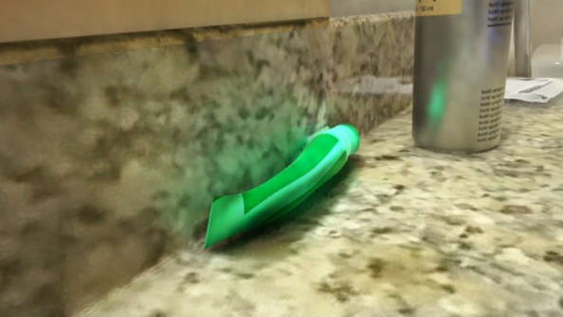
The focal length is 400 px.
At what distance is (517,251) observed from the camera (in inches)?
5.30

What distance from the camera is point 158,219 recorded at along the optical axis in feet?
0.483

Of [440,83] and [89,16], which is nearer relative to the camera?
[89,16]

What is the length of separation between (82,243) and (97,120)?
0.038 metres

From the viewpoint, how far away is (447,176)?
0.201 metres

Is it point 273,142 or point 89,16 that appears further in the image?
point 273,142

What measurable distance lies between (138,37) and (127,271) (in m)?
0.078

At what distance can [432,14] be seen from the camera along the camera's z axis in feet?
0.704

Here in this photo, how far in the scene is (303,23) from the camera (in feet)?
0.665

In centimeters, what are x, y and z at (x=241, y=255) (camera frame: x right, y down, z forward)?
(-1.5, 3.6, 15.0)

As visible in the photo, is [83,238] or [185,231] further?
[185,231]

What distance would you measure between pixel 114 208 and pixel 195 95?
0.164 ft

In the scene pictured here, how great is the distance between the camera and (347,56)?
0.247 meters

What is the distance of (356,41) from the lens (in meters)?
0.254

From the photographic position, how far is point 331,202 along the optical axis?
0.185 meters

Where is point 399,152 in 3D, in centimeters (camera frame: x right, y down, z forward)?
(7.2, -0.4, 24.2)

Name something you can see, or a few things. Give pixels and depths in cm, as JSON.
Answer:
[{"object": "grey spray can", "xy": [472, 82], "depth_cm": 21.4}, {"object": "silver flat packet", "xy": [519, 91], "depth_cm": 33.4}]
